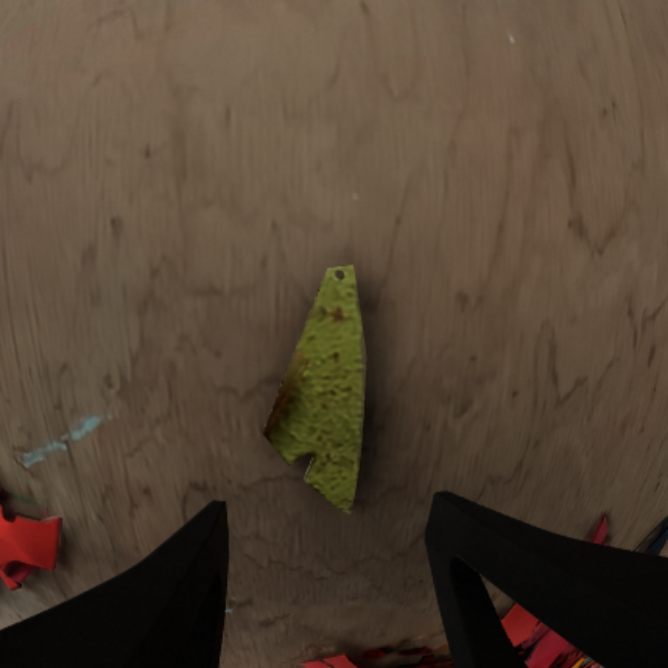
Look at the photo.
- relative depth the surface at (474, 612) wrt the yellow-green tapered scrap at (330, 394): -0.05 metres
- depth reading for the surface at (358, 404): 0.12 metres
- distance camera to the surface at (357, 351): 0.11 metres
